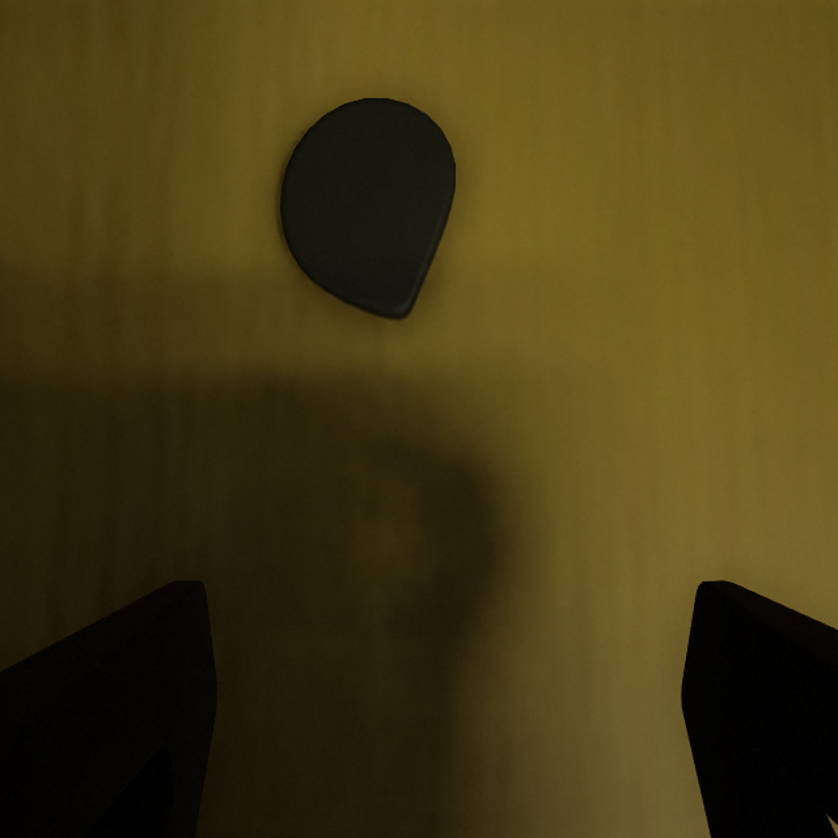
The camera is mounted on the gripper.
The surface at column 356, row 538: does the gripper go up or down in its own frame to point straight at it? Down
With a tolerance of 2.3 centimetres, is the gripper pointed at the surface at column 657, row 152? No
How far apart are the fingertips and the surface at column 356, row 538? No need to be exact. Approx. 4 centimetres
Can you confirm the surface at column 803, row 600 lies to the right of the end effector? Yes
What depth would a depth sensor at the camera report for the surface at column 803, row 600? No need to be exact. Approx. 11 centimetres
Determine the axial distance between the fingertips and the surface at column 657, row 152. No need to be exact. Approx. 6 centimetres
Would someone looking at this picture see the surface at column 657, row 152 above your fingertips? Yes
